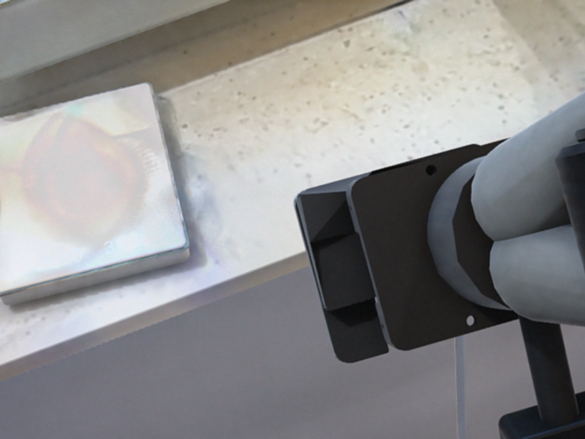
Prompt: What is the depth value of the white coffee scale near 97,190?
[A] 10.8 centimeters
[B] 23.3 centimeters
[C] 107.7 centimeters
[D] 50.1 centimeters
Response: C

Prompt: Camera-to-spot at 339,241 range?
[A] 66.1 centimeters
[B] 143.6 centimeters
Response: A

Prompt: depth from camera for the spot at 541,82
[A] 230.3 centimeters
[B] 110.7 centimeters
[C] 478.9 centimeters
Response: B

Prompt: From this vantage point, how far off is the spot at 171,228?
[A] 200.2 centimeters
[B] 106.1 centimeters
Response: B

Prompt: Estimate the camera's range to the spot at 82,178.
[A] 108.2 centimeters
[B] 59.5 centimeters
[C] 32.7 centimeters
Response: A

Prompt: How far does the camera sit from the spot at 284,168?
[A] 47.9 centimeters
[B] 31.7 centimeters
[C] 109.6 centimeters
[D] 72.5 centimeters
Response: C

